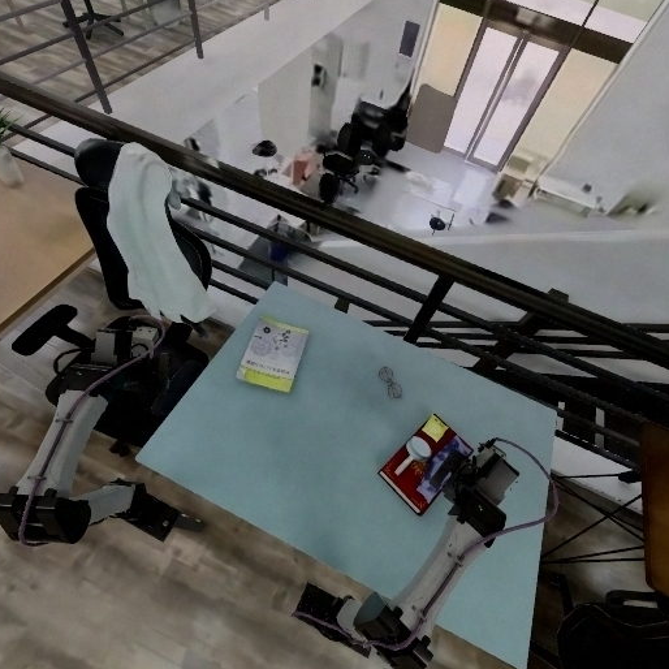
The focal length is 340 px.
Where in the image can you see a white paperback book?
(281,354)

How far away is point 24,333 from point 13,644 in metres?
1.196

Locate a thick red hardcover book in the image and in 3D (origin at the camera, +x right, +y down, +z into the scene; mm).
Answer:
(408, 482), at (223, 450, 1000)

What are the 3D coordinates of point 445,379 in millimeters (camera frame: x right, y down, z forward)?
(420, 177, 1275)

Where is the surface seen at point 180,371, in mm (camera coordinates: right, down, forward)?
(-572, 147, 1286)

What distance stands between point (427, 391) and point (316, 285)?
724 millimetres

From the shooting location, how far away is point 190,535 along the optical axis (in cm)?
152.3

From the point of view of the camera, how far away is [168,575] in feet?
4.697

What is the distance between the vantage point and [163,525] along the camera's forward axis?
890mm

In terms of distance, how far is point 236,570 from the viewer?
1.469 m

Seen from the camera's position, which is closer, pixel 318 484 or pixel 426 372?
pixel 318 484

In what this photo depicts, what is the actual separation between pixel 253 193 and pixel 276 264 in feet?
1.210

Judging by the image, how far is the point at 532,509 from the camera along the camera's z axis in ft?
3.441

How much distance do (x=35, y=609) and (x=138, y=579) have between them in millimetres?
375

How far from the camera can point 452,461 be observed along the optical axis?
0.756 m

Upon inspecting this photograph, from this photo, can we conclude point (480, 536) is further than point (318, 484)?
No

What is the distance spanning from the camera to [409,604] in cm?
48.9

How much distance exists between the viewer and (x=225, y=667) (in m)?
1.289

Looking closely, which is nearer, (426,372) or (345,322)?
(426,372)

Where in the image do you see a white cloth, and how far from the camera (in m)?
[137, 215], 1.117 m
